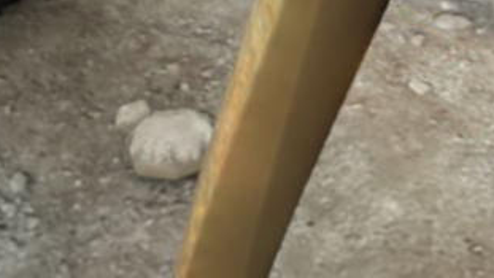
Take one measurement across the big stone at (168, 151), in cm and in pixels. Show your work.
Real span ~ 3.4 cm
Edge pixels: (166, 111), (171, 179)
Apparent span = sqrt((171 - 166)**2 + (179 - 111)**2) = 68 px
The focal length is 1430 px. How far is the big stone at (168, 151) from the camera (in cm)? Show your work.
Depth = focal length * real span / apparent span = 1430 * 3.4 / 68 = 71.5 cm
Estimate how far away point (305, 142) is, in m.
0.445
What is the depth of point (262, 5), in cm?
39.3
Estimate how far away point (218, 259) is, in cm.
49.2
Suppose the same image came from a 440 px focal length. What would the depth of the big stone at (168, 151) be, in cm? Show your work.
Depth = focal length * real span / apparent span = 440 * 3.4 / 68 = 22.0 cm
